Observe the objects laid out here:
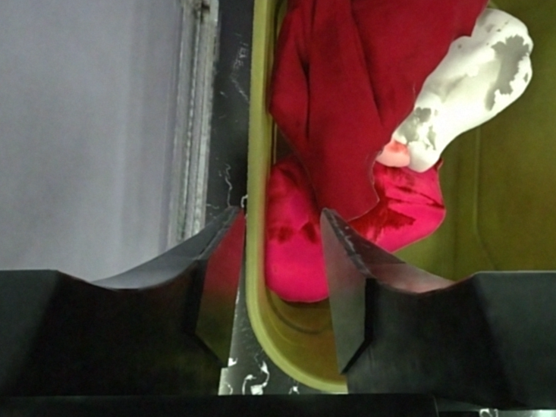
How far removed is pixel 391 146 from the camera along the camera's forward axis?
302 mm

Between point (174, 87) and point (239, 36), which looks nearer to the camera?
point (239, 36)

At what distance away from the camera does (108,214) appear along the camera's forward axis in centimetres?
29.2

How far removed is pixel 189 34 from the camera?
45.0 centimetres

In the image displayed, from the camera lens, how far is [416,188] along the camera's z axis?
0.324m

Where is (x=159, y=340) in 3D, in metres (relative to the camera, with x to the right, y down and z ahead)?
(-0.022, 0.024, 0.063)

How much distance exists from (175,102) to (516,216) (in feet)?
1.443

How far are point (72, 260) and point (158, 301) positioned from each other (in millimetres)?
209

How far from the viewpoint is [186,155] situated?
438 mm

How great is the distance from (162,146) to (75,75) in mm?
215

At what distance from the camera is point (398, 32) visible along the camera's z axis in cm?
25.5

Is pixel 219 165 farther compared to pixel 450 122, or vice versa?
pixel 219 165

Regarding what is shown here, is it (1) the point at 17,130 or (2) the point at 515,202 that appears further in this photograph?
(2) the point at 515,202

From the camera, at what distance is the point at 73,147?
23.2cm

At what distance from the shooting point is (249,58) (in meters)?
0.421

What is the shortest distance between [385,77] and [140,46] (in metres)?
0.234

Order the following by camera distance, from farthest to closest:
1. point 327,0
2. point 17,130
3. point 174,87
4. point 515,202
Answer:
point 174,87 → point 515,202 → point 327,0 → point 17,130

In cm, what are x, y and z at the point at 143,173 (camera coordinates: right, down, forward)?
(-14.0, -3.6, 37.7)

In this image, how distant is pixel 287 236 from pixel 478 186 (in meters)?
0.244

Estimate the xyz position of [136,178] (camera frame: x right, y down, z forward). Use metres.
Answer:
(-0.139, -0.028, 0.354)

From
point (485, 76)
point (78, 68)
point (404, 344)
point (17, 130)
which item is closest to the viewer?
point (404, 344)

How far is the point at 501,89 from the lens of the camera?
0.299 metres

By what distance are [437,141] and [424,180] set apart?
4.3cm
